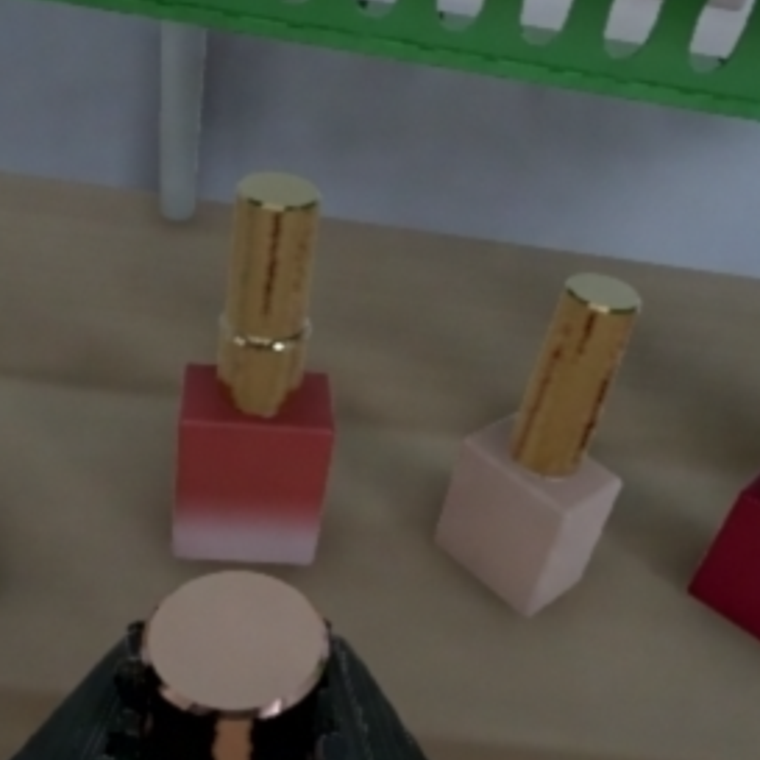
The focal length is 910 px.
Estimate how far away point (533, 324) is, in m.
0.31
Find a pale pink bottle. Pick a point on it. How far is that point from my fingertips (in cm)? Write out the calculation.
Where the fingertips would meet: pixel (235, 673), depth ≈ 9.6 cm
Pale pink bottle: pixel (535, 541), depth ≈ 19.0 cm
Forward = object depth - fingertip depth = 19.0 - 9.6 = 9.4 cm
Right of the fingertips ≈ 5.4 cm
Down from the fingertips ≈ -0.1 cm
Straight-line distance = √(forward² + right² + down²) = √(9.4² + 5.4² + (-0.1)²) = 10.8 cm
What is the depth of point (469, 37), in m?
0.12
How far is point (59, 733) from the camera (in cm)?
6.8
